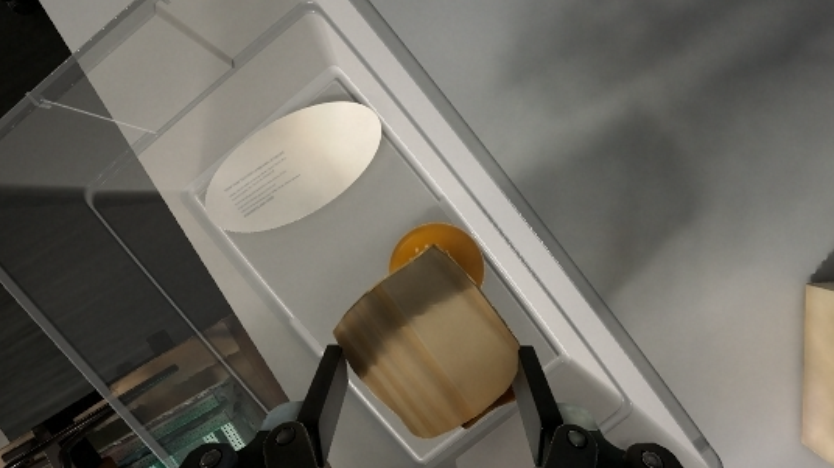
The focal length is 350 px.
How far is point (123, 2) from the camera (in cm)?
25.0
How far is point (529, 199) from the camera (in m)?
0.262
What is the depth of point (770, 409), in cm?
27.5
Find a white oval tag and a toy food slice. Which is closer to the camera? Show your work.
White oval tag: at (322, 136), depth ≈ 25.1 cm
Toy food slice: at (425, 367), depth ≈ 14.0 cm
Comparison: 14.0 < 25.1
Closer: toy food slice
